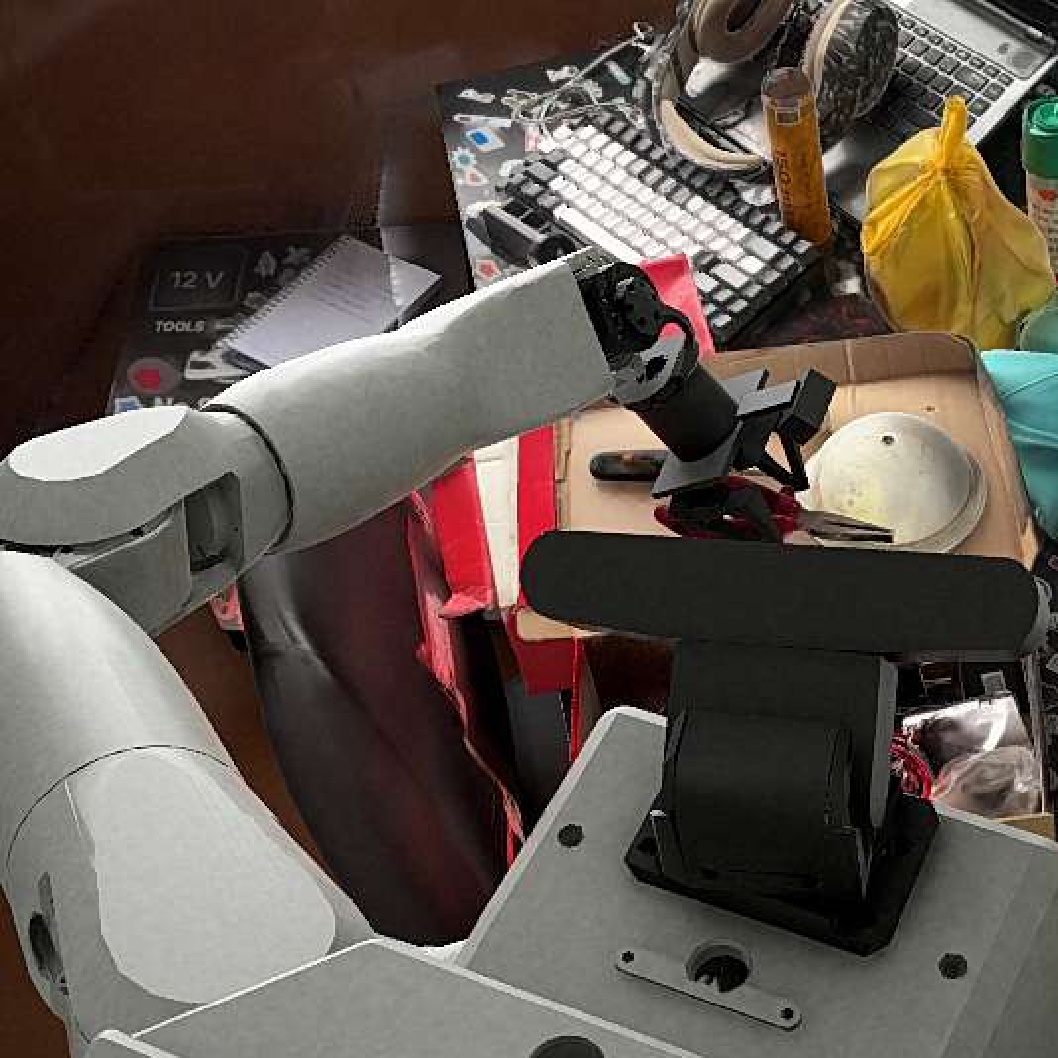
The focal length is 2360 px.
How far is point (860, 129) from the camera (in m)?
2.165
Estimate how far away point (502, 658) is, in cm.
286.8
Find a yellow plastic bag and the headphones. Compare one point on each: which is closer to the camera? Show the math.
Yellow plastic bag: pixel (957, 224), depth ~ 190.5 cm
Headphones: pixel (747, 20), depth ~ 223.5 cm
Comparison: 190.5 < 223.5
Answer: yellow plastic bag
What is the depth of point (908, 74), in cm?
217.7
